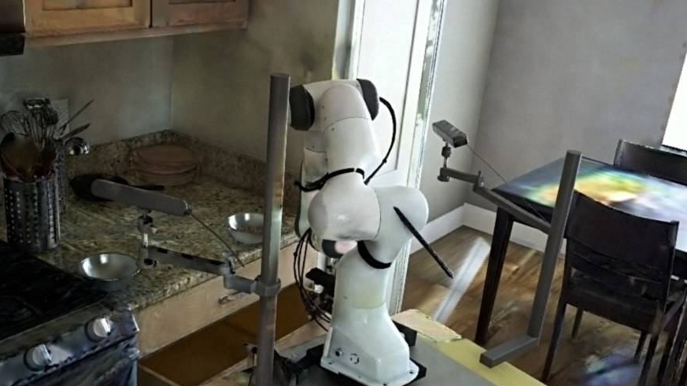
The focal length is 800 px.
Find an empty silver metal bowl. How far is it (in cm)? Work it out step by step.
Position in the image: (98, 269)
Opposite edges: (77, 272), (137, 272)
Span in pixels = 137 − 77 = 60 px
Physical span ≈ 12.7 cm
Distance from the camera = focal length × physical span ÷ span in pixels = 800 × 12.7 ÷ 60 = 169.3 cm
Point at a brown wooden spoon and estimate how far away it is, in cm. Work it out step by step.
Position in the image: (12, 152)
Opposite edges: (3, 137), (35, 167)
Span in pixels = √((35 − 3)² + (167 − 137)²) = 44 px
Physical span ≈ 10.0 cm
Distance from the camera = focal length × physical span ÷ span in pixels = 800 × 10.0 ÷ 44 = 181.8 cm
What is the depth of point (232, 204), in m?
2.348
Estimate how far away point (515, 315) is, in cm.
389.7
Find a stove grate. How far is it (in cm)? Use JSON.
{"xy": [28, 259], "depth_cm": 184.1}
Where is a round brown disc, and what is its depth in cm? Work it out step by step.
Position in the image: (156, 159)
Opposite edges: (136, 156), (199, 156)
Span in pixels = 199 − 136 = 63 px
Physical span ≈ 18.5 cm
Distance from the camera = focal length × physical span ÷ span in pixels = 800 × 18.5 ÷ 63 = 234.9 cm
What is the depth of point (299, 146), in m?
2.333
